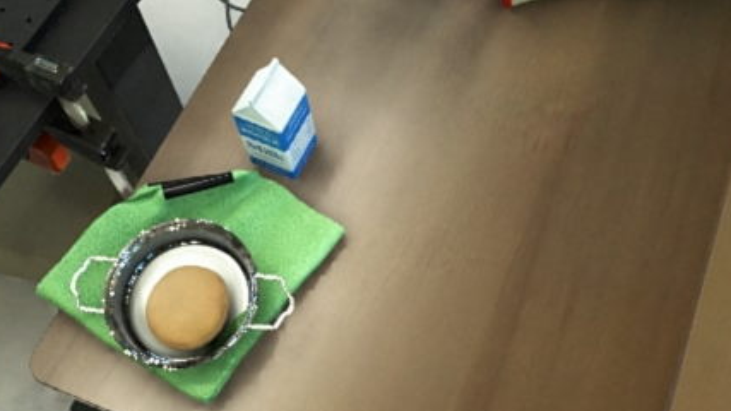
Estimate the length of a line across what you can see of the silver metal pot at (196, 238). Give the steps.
Real span ≈ 9.9 cm
Edge pixels: (148, 229), (213, 359)
Apparent span = √((213 − 148)² + (359 − 229)²) = 145 px
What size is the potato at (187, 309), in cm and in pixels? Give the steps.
Real span ≈ 5.6 cm
Edge pixels: (187, 265), (187, 350)
Apparent span = 350 − 265 = 85 px
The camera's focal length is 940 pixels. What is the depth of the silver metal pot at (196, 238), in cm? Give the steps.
Distance from the camera = focal length × real span ÷ apparent span = 940 × 9.9 ÷ 145 = 64.2 cm
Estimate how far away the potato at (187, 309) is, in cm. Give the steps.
Distance from the camera = focal length × real span ÷ apparent span = 940 × 5.6 ÷ 85 = 61.9 cm
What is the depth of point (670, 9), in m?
0.810
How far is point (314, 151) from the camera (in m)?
0.729
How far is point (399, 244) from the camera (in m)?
0.694
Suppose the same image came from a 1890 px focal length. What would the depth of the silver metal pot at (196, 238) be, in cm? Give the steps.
Distance from the camera = focal length × real span ÷ apparent span = 1890 × 9.9 ÷ 145 = 129.0 cm
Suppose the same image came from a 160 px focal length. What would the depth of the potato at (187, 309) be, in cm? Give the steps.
Distance from the camera = focal length × real span ÷ apparent span = 160 × 5.6 ÷ 85 = 10.5 cm
